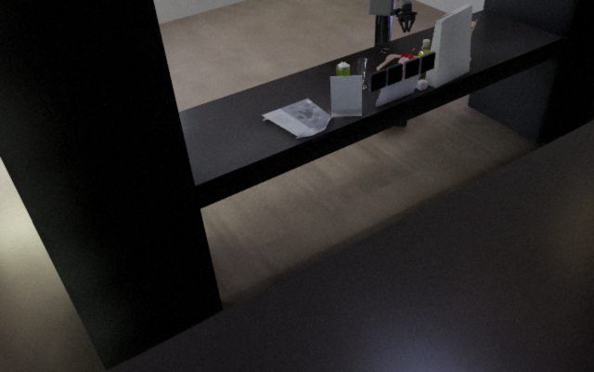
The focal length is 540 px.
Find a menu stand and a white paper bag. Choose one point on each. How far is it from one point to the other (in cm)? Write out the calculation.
Menu stand: pixel (348, 93), depth ≈ 257.8 cm
White paper bag: pixel (452, 38), depth ≈ 270.6 cm
Offset in the image plane ≈ 60.9 cm
Depth offset = 270.6 − 257.8 = 12.8 cm
Distance = √(offset in the image plane² + depth offset²) = √(60.9² + 12.8²) = 62.2 cm
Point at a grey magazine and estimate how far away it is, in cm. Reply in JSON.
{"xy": [308, 119], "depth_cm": 260.3}
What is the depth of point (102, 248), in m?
2.119
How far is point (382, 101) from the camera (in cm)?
268.4
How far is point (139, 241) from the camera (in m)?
2.199
